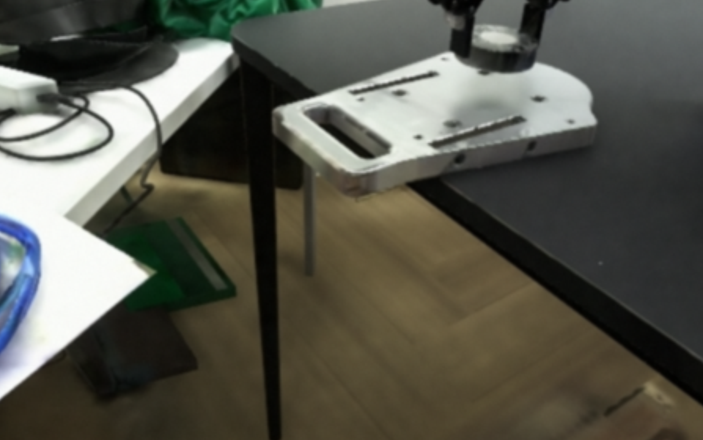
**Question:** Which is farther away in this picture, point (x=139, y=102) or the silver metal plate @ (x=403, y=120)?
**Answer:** Point (x=139, y=102)

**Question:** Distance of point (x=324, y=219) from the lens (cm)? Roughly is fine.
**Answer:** Around 177 centimeters

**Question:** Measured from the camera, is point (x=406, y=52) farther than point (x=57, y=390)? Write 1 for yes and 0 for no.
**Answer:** 0

